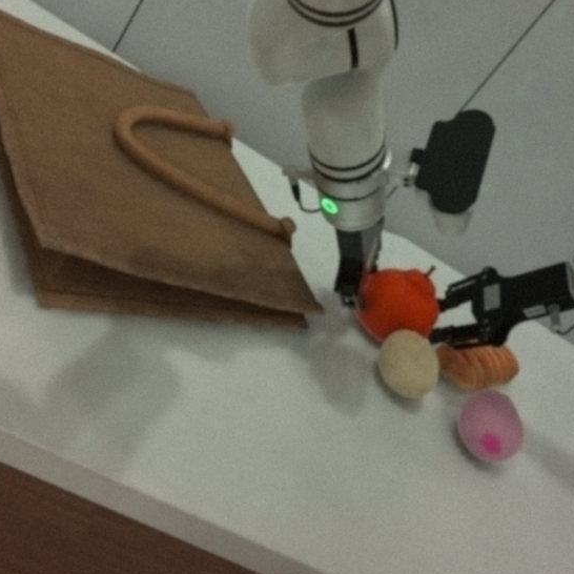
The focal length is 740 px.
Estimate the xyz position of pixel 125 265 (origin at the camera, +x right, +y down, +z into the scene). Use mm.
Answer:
(-116, -16, 530)

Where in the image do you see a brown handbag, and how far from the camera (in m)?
(70, 91), 0.685 m

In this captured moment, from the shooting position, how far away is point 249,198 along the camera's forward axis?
2.414 ft

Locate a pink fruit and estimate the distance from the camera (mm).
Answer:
[486, 426], 678 mm

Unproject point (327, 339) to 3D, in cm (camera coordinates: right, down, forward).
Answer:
(3.8, 4.9, 70.0)

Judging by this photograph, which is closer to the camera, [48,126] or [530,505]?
[48,126]

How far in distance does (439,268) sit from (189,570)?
74.1 centimetres

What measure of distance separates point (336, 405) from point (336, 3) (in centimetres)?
36.2

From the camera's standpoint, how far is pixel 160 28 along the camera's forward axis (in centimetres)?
87.8

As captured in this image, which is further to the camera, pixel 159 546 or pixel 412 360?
pixel 159 546

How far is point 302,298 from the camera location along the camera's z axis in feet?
2.193

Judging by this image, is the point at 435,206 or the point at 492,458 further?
the point at 492,458

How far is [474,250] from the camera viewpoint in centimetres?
104.2

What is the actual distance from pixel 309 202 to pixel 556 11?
368mm

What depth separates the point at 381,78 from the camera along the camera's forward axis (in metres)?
0.478

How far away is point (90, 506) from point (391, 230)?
0.744 meters

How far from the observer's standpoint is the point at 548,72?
90.1 centimetres

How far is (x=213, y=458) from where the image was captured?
49.6 centimetres

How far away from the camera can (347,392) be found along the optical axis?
2.142ft
